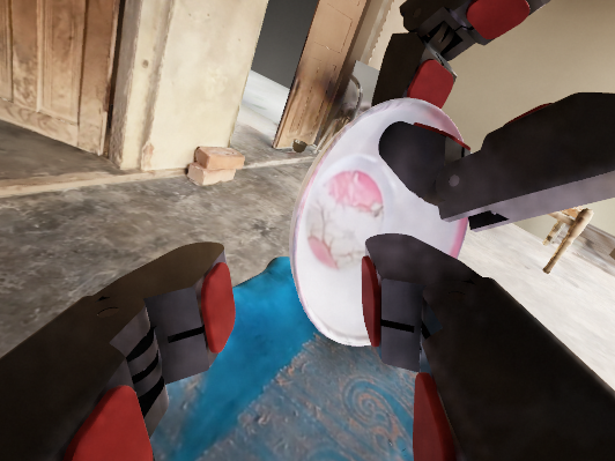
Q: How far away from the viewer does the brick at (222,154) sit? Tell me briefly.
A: It's 1807 mm away.
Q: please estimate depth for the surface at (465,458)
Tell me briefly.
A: About 63 mm.
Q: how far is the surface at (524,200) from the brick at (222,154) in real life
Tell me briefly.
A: About 1769 mm apart.
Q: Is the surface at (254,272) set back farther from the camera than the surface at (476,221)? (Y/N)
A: Y
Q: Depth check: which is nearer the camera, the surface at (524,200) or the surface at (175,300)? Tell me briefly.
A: Closer: the surface at (175,300)
